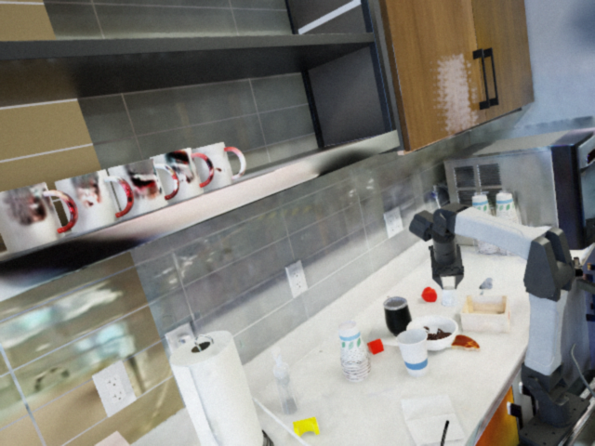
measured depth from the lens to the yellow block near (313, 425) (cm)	101.5
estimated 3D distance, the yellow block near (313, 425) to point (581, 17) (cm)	205.1
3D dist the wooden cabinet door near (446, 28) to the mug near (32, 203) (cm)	135.2
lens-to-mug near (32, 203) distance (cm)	61.3
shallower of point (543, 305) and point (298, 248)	point (543, 305)
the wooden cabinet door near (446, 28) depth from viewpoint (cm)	137.4
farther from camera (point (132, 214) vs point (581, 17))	point (581, 17)
